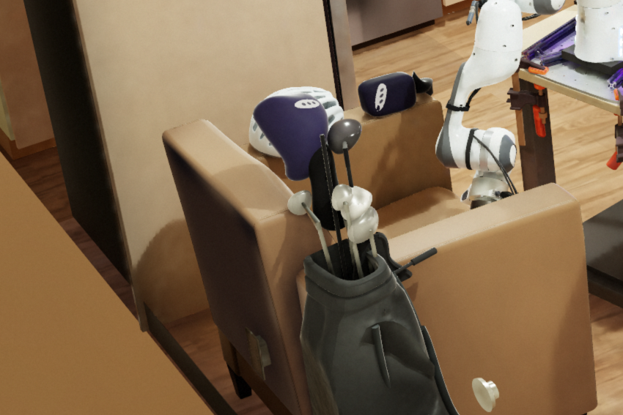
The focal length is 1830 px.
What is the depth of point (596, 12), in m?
4.490
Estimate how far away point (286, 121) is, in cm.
392.3
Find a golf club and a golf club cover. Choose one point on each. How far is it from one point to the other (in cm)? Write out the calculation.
Golf club: at (369, 224), depth ≈ 387.9 cm
Golf club cover: at (404, 89), depth ≈ 465.4 cm
Offset across the image ≈ 35.5 cm
Depth offset = 465.4 - 387.9 = 77.5 cm
Distance = sqrt(offset across the image^2 + depth offset^2) = sqrt(35.5^2 + 77.5^2) = 85.2 cm
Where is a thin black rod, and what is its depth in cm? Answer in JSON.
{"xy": [328, 167], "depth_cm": 388.9}
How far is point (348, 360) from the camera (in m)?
3.865
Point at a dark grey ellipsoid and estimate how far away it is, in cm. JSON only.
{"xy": [349, 137], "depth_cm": 393.4}
